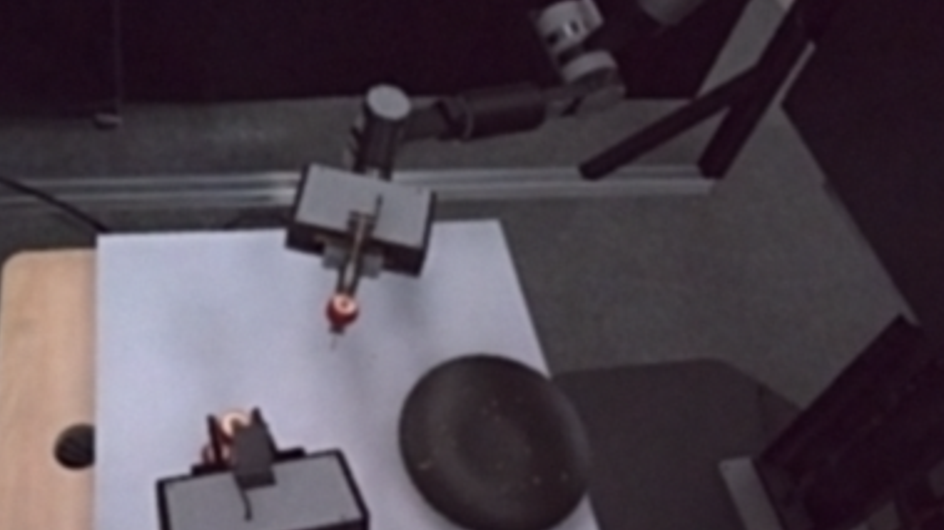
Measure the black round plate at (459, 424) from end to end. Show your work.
True span: about 20.9 cm
Edges: (423, 375), (567, 520)
Span in pixels = sqrt((567 - 423)^2 + (520 - 375)^2) = 204 px
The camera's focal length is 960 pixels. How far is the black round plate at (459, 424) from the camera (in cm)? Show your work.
Distance = focal length * true span / span in pixels = 960 * 20.9 / 204 = 98.4 cm
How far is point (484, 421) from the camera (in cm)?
103.7
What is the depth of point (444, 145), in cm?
221.8
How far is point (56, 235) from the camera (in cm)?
183.8
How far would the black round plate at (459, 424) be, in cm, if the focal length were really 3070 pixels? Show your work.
Distance = focal length * true span / span in pixels = 3070 * 20.9 / 204 = 314.5 cm
